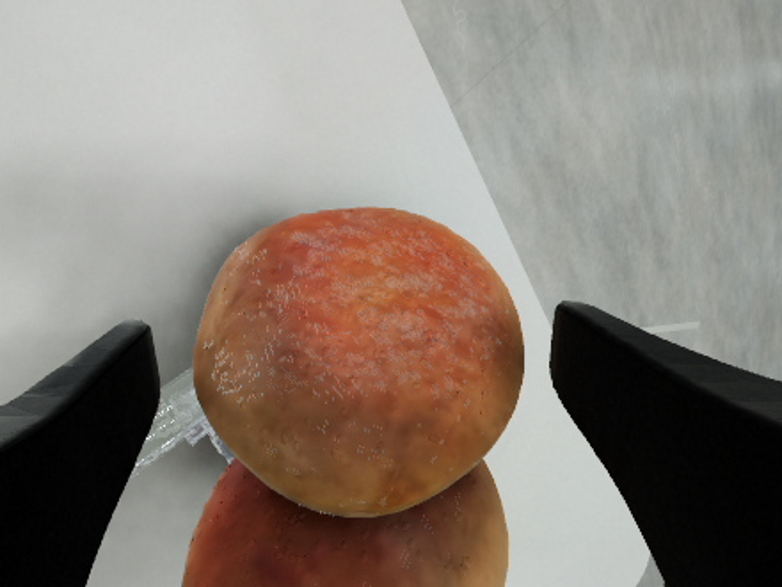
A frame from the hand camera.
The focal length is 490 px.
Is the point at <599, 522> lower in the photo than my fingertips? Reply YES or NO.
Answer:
YES
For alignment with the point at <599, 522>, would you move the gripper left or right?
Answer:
right
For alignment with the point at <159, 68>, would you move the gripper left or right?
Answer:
left
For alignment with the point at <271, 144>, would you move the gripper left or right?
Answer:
left
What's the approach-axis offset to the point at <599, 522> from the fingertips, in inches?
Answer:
4.6 in
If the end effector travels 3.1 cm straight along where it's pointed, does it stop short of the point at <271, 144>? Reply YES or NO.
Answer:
YES
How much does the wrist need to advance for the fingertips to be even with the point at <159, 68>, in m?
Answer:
0.049 m
